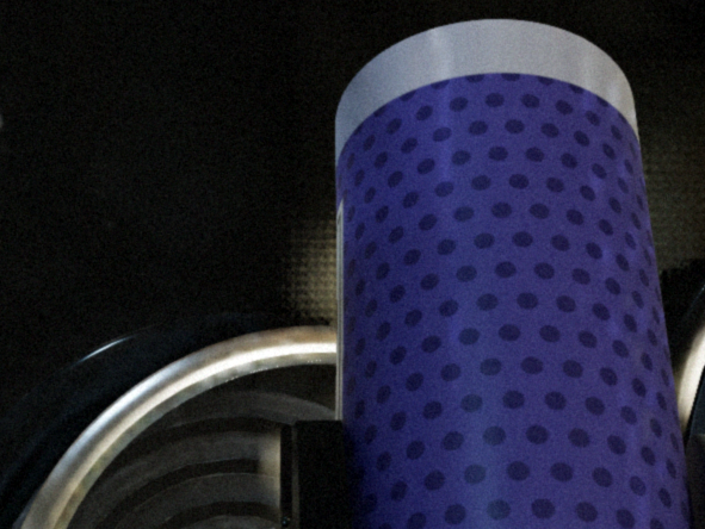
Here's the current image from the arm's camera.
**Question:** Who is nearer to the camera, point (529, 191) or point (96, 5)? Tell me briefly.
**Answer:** Should be point (529, 191).

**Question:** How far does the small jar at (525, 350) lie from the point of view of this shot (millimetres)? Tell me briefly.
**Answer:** Somewhere near 153 mm.

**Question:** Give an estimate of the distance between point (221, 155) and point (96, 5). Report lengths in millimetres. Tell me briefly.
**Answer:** My estimate is 57 mm.

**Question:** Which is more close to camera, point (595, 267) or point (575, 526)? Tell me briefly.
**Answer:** The closer one is point (575, 526).

